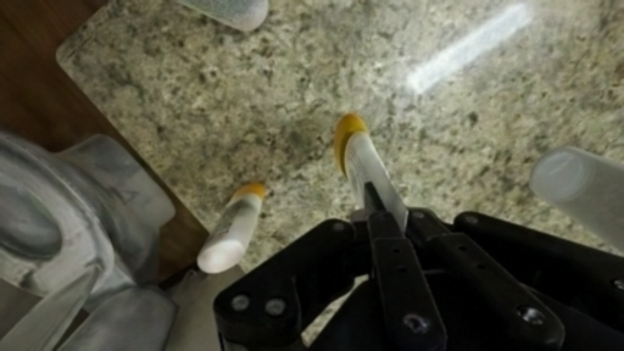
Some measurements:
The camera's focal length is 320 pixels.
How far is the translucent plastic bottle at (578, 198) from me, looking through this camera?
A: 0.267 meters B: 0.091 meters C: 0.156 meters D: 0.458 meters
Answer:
A
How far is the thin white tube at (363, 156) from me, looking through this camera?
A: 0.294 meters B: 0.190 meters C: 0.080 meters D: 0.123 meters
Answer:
B
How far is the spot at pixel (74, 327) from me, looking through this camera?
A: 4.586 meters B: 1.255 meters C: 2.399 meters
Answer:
B
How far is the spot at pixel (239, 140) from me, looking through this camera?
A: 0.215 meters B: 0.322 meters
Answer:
B
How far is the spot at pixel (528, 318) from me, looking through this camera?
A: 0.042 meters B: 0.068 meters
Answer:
B
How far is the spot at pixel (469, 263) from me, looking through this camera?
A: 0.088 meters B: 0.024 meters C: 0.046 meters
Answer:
A
